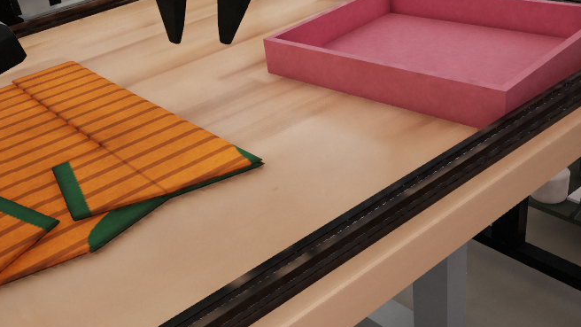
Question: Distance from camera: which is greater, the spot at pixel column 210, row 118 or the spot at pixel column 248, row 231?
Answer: The spot at pixel column 210, row 118.

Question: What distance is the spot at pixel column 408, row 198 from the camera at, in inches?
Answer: 16.7 inches.

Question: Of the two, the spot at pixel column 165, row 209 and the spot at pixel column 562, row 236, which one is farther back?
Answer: The spot at pixel column 562, row 236.

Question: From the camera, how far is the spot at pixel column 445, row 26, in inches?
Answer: 29.2 inches.

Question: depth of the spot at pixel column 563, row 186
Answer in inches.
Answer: 62.3 inches.

